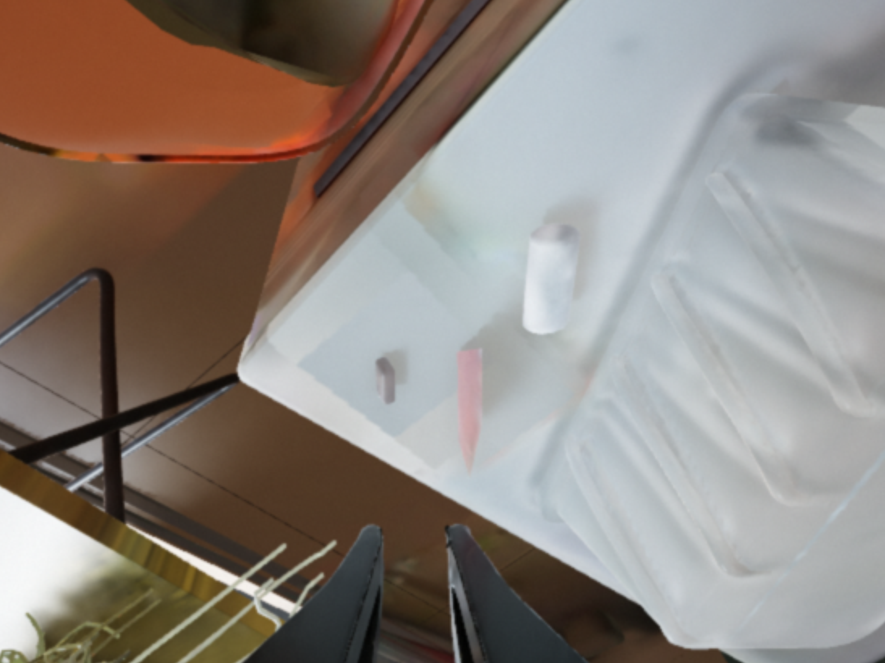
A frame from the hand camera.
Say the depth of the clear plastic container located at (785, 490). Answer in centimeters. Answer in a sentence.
The clear plastic container located at (785, 490) sits about 13.7 cm away.
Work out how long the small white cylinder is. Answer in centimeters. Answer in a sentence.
It measures roughly 4.6 cm.
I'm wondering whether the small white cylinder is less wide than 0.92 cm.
no
